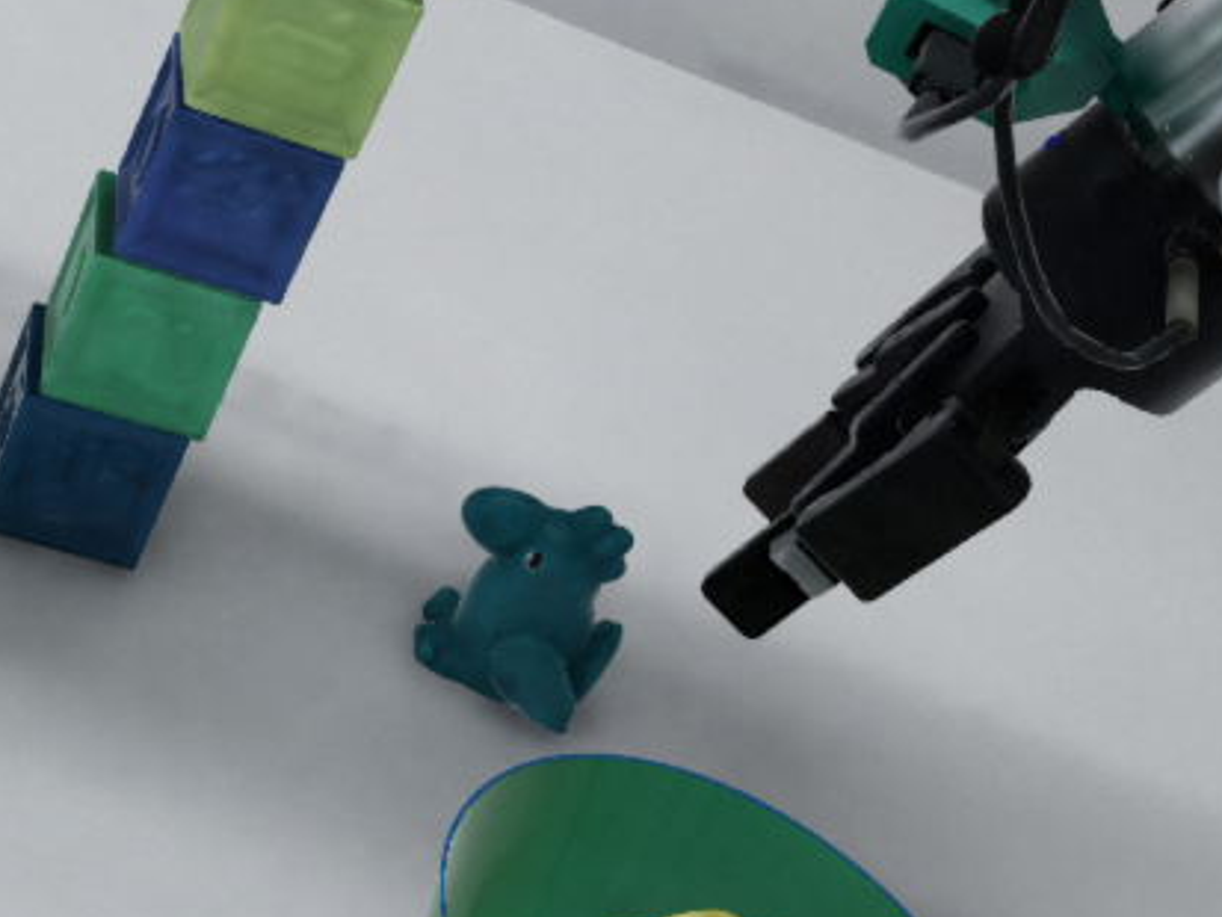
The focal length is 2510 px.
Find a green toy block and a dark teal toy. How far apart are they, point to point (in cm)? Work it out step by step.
Green toy block: at (164, 362), depth ≈ 76.3 cm
Dark teal toy: at (551, 643), depth ≈ 79.8 cm
Difference across the image ≈ 15.2 cm
Depth difference = 79.8 − 76.3 = 3.5 cm
Straight-line distance = √(difference across the image² + depth difference²) = √(15.2² + 3.5²) = 15.6 cm
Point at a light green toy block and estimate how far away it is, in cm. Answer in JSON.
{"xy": [297, 36], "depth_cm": 71.5}
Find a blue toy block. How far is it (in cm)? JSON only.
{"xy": [217, 214], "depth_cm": 74.0}
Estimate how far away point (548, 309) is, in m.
1.064
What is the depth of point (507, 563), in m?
0.799
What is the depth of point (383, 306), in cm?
101.1
